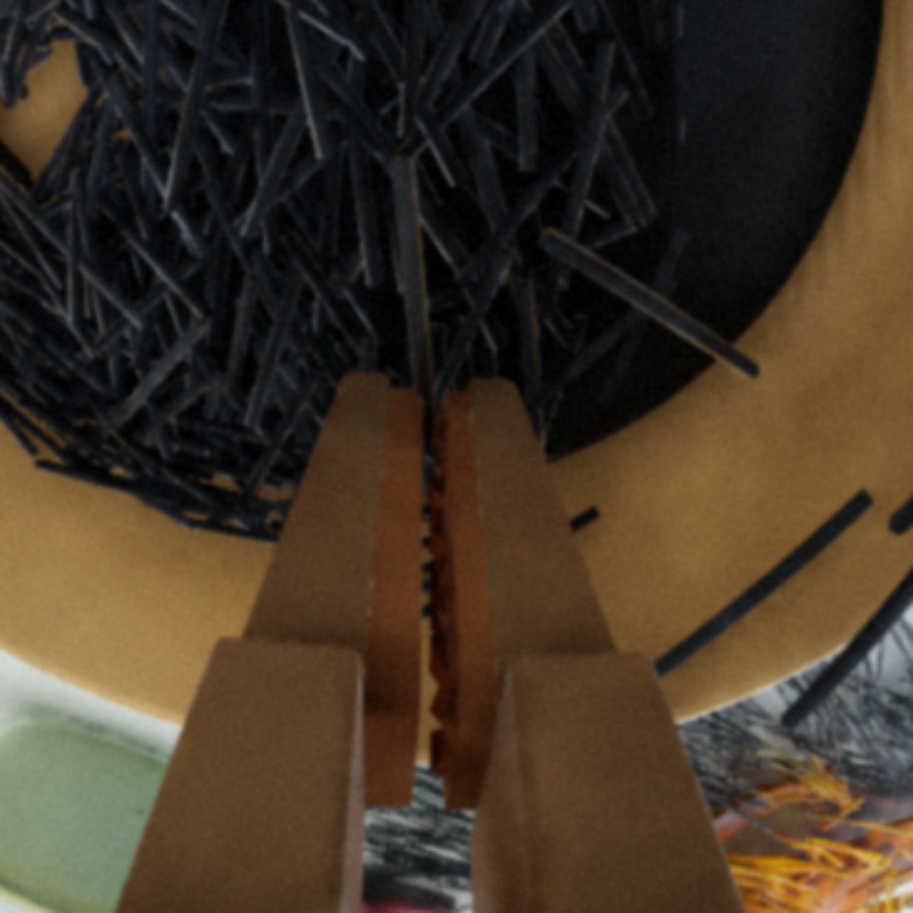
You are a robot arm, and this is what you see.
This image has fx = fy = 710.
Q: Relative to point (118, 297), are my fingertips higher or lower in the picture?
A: Lower
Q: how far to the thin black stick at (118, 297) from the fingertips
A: About 1.7 inches
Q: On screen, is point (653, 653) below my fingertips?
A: Yes
